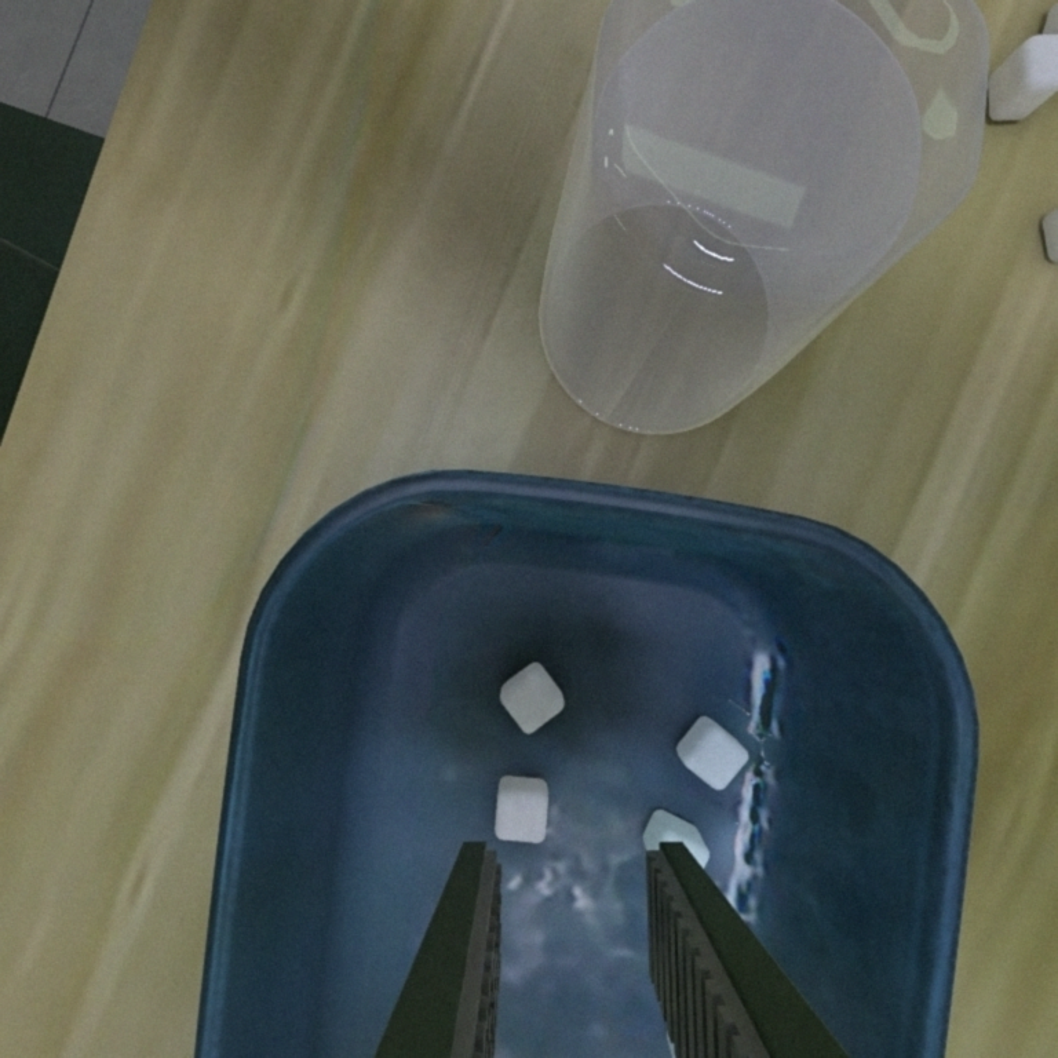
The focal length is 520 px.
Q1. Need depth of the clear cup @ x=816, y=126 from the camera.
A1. 8.4 centimetres

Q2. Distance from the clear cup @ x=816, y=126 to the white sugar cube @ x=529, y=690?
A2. 14.9 centimetres

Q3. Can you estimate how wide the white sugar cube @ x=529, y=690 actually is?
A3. 1.7 centimetres

